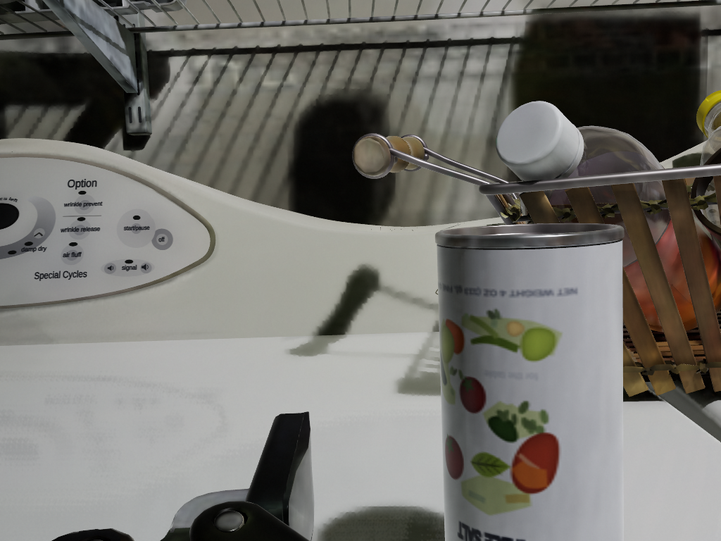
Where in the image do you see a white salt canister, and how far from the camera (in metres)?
(505, 446), 0.155 metres

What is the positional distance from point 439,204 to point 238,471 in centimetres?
66.5

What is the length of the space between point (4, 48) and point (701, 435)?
881 millimetres

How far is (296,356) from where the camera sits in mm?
483

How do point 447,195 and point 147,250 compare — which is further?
point 447,195

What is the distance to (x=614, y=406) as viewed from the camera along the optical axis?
0.158 metres

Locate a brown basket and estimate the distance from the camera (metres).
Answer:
[397,156], 0.391 metres

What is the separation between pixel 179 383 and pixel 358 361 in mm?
109

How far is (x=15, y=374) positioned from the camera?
1.516 feet

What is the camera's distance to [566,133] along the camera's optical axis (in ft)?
0.969

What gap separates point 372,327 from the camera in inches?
21.75

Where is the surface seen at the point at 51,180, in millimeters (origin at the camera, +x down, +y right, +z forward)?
(-74, -255, 611)

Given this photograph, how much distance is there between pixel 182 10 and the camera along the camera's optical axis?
88.4 centimetres

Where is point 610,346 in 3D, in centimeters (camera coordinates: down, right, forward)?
(1.6, 5.3, 15.6)

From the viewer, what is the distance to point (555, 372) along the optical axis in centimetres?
15.1

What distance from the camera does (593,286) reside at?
152 mm

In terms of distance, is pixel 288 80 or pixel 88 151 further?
pixel 288 80

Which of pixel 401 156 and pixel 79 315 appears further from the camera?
pixel 79 315

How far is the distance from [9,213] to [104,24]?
0.855 feet
